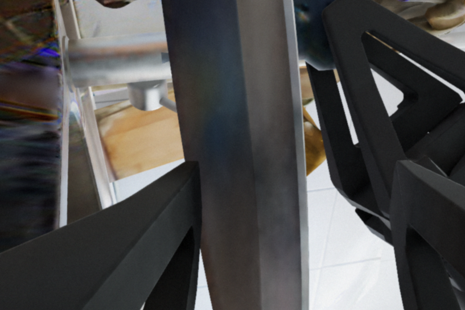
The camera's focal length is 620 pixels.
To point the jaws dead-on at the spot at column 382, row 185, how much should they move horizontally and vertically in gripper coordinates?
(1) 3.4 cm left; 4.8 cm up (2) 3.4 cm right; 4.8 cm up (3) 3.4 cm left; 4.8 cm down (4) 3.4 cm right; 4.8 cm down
4
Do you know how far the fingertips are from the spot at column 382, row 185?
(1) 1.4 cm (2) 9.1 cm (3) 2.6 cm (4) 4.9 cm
2
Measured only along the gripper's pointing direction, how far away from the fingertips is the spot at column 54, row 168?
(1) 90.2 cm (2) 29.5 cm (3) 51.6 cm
2
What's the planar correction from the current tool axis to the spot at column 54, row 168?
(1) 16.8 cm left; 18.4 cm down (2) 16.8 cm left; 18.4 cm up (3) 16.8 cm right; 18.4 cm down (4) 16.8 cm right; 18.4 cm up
1
